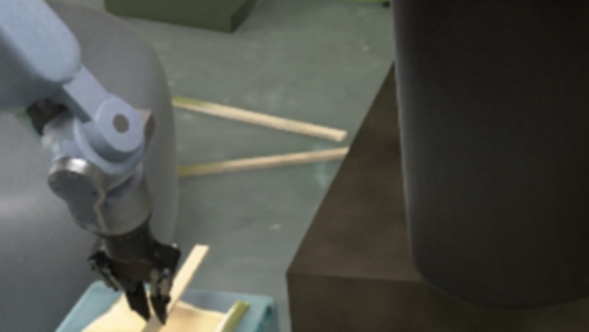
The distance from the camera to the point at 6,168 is 4.07 metres.
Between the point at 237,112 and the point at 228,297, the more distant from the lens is the point at 237,112.
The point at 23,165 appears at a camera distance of 4.08 metres.
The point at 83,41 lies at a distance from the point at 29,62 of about 0.75 metres.
